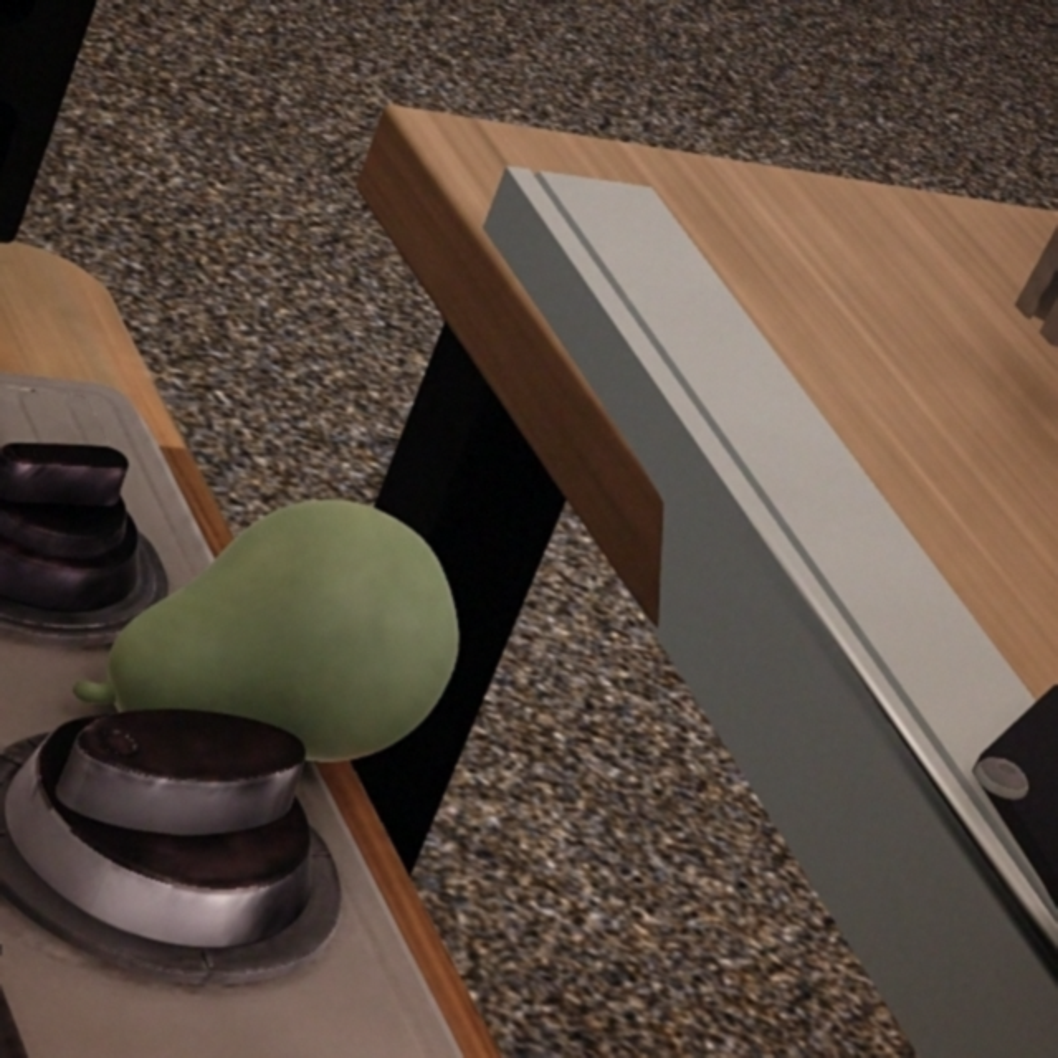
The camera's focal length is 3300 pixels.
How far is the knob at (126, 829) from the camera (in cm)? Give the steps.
True span: about 4.6 cm
Edge pixels: (8, 829), (309, 829)
Apparent span = 309 - 8 = 301 px
Depth = focal length * true span / apparent span = 3300 * 4.6 / 301 = 50.4 cm
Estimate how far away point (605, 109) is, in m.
2.401
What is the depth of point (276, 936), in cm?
49.3
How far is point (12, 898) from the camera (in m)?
0.481
